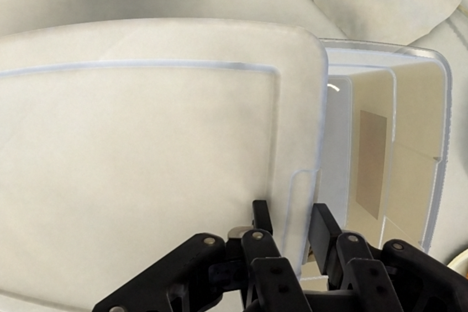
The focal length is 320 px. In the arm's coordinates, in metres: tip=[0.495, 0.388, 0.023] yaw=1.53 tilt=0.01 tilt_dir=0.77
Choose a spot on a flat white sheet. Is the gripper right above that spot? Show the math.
Flat white sheet: at (401, 0)
Going straight down, the gripper lands at: (269, 162)
Gap right in the image ≈ 0.105 m
Gap up in the image ≈ 0.149 m
Image right, in the arm's axes = (cos(yaw), sin(yaw)) = (cos(1.53), sin(1.53)) = (0.041, 0.999)
Image up, in the arm's axes = (-sin(yaw), cos(yaw)) = (-0.999, 0.041)
Move = gap right × image right + gap up × image up = 0.105 × (0.041, 0.999) + 0.149 × (-0.999, 0.041) = (-0.145, 0.111) m
New position = tip + move = (0.495, 0.388) + (-0.145, 0.111) = (0.350, 0.499) m
Length of the move = √((-0.145)² + 0.111²) = 0.183 m
Lined up (within 0.02 m)? 0.183 ≥ 0.02, so no
